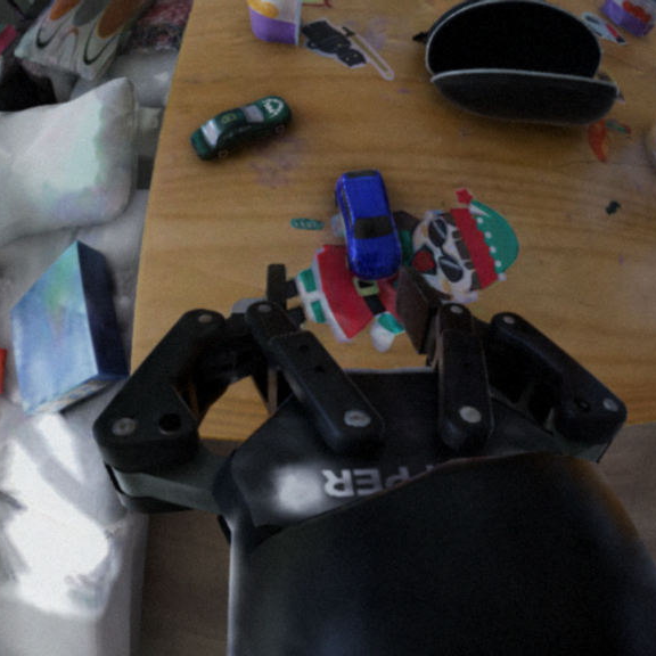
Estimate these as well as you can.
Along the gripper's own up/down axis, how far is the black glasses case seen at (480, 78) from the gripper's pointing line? 106 millimeters up
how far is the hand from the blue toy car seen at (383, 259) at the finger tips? 59 millimeters
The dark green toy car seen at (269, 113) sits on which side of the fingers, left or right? Left
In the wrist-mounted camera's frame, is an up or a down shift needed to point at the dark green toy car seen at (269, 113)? Up
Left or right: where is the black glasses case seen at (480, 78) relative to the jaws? Right
